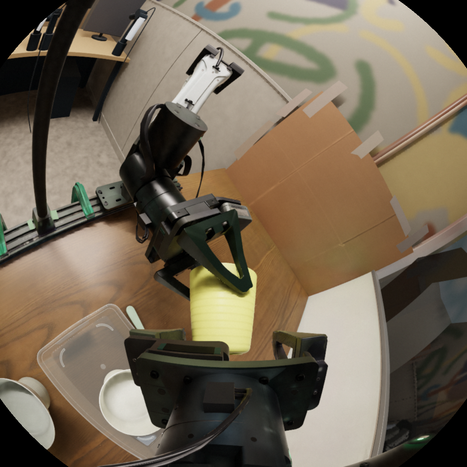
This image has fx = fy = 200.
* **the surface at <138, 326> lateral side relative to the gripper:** left
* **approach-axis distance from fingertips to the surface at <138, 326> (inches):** 7.4
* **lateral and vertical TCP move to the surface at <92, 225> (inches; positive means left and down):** [+13.3, -5.3]
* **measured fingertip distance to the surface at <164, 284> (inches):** 4.0
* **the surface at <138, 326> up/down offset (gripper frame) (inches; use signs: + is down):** +3.5
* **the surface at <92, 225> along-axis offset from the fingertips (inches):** 8.1
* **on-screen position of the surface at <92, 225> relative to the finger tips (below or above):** above
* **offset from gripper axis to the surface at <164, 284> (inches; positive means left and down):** [+3.2, -1.8]
